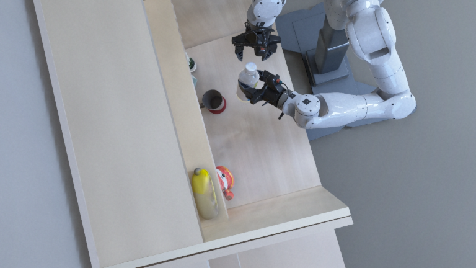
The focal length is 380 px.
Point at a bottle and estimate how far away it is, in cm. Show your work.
Location: (253, 77)
Edges: (238, 74), (258, 80)
Span in pixels = sqrt((258 - 238)^2 + (80 - 74)^2) = 21 px
True span: about 7.1 cm
Depth = focal length * true span / span in pixels = 380 * 7.1 / 21 = 128.5 cm
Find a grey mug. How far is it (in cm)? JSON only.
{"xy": [211, 101], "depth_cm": 171.2}
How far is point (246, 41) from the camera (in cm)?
113.4
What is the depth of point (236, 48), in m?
1.150
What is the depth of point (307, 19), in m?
2.382
